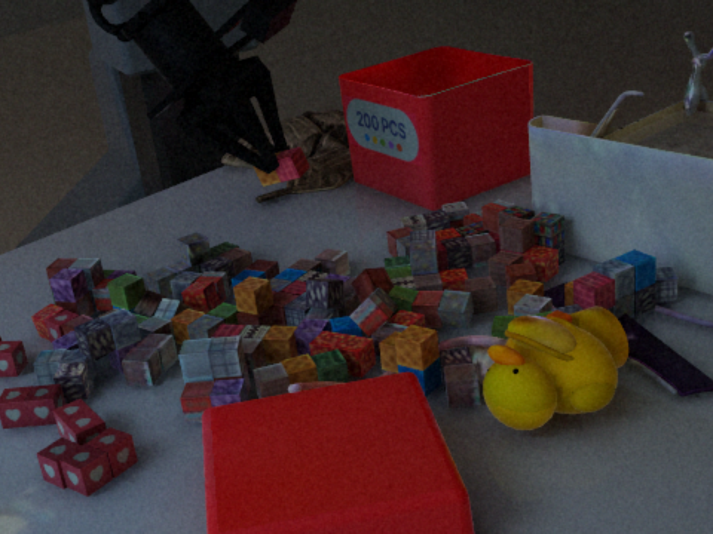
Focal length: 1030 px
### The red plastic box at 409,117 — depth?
approximately 93.5 centimeters

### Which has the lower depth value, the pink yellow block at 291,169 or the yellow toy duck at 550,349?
the yellow toy duck

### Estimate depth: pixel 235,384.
approximately 67.1 centimeters

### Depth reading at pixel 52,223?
approximately 149.7 centimeters

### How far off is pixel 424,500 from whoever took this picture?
approximately 51.7 centimeters

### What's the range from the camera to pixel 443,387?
approximately 67.4 centimeters

